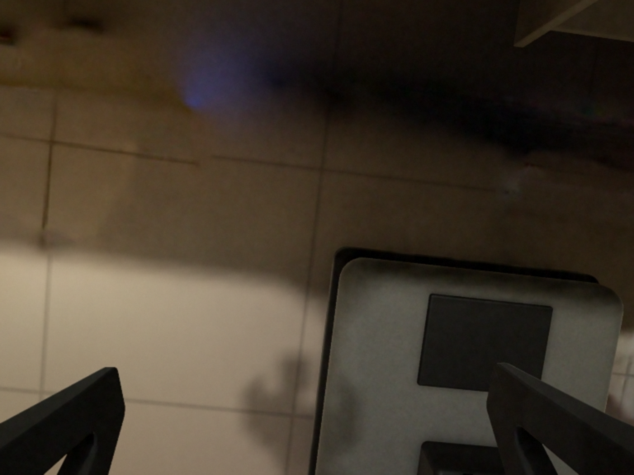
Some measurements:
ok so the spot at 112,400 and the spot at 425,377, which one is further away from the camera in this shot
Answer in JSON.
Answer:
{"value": "spot at 425,377"}
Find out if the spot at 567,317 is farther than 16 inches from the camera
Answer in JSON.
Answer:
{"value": true}
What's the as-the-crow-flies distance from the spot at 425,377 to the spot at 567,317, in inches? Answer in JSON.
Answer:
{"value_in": 9.7}
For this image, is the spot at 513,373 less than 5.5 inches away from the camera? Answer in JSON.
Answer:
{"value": true}
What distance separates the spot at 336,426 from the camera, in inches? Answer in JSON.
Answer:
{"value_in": 29.5}
